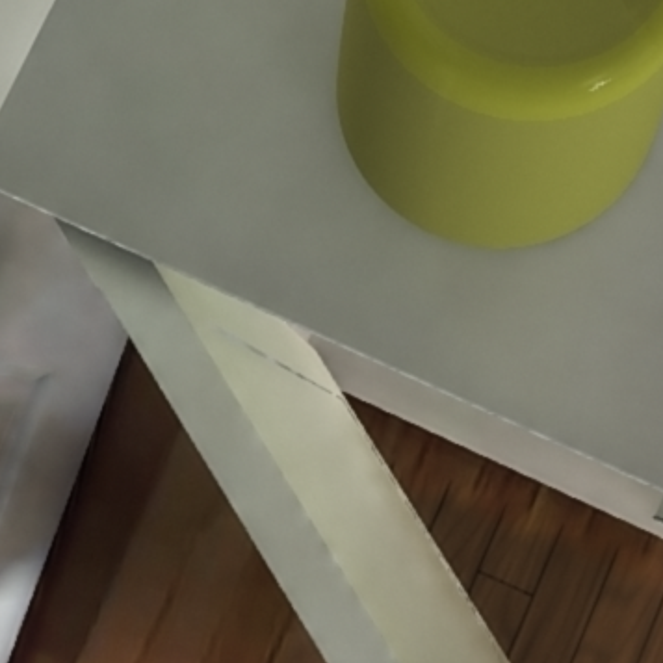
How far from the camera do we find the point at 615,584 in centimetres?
105.4

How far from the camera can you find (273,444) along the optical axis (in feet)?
0.947

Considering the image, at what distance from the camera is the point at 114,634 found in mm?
1076

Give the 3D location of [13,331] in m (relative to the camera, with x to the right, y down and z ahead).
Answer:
(-0.227, 0.000, 0.818)

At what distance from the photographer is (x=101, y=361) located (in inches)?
41.00

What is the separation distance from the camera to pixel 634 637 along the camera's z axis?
1047 millimetres

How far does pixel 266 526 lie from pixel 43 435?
28.55 inches

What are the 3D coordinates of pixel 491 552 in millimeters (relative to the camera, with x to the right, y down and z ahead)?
(153, 211, 1064)

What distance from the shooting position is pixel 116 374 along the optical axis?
1104mm

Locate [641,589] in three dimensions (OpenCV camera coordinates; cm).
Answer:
(29.5, 24.5, 105.2)

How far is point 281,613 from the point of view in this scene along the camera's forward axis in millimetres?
1069

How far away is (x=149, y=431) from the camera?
1.096 metres

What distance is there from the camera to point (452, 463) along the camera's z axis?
1075 mm
